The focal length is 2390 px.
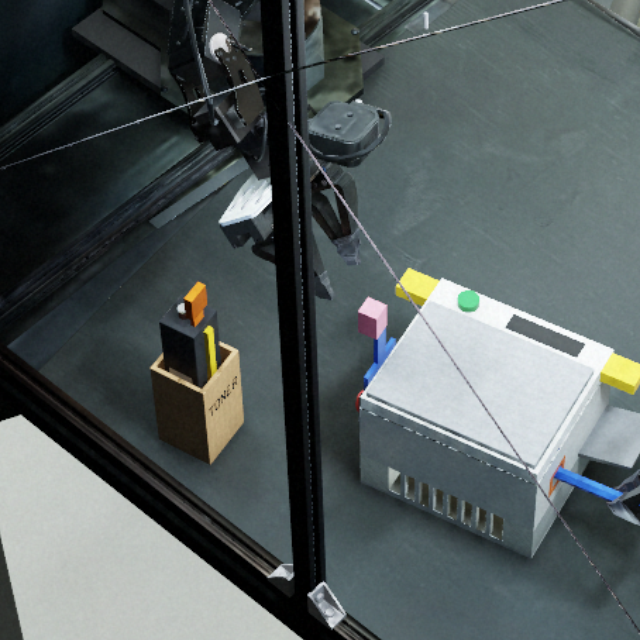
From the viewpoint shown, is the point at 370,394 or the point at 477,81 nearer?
the point at 370,394

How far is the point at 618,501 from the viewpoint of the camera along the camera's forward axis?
2014 millimetres

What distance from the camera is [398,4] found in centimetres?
250.4

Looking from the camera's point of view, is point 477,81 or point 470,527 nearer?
point 470,527

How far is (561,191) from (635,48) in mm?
216

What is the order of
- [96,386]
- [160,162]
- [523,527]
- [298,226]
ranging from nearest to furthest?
[298,226] < [523,527] < [96,386] < [160,162]

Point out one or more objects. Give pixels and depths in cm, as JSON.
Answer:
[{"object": "carton", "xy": [176, 408], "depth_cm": 211.7}]

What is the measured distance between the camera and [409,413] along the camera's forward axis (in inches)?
79.77

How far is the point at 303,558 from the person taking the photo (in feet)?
6.502

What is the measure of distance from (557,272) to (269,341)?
0.286 meters

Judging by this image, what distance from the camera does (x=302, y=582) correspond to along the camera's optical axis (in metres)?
2.026

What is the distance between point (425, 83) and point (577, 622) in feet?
2.143

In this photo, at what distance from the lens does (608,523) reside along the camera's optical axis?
2109 millimetres

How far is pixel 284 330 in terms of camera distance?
1.756 metres

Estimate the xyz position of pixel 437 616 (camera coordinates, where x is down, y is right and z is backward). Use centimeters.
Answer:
(25.4, 10.1, -205.3)

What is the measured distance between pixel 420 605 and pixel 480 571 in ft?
0.204

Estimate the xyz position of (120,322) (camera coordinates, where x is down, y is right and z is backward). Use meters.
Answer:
(0.002, -0.188, -2.263)

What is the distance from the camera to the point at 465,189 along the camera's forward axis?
92.87 inches
